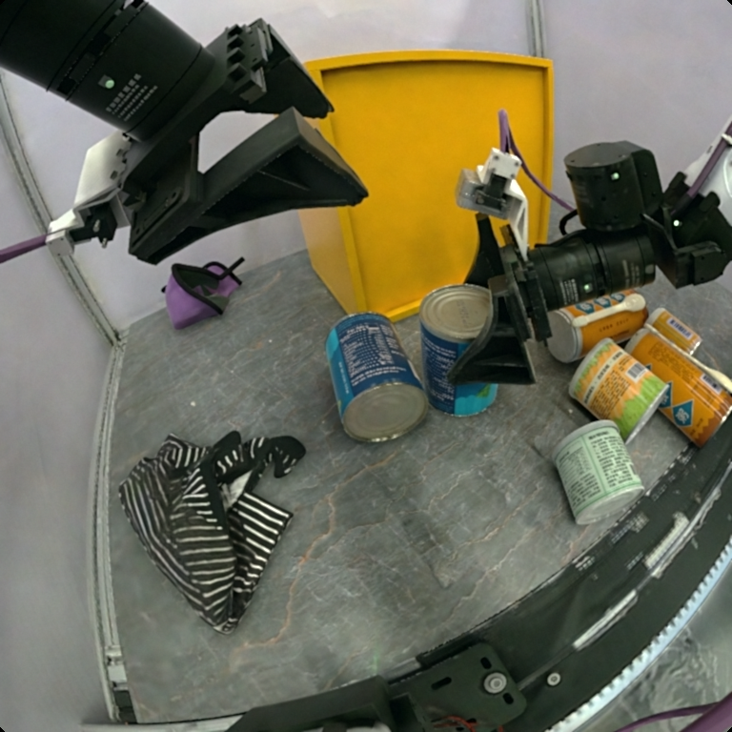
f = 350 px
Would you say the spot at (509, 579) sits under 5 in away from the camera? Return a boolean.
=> false
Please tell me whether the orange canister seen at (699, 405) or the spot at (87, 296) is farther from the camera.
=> I think the spot at (87, 296).
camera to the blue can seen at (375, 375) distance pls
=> Close to 12.3 in.
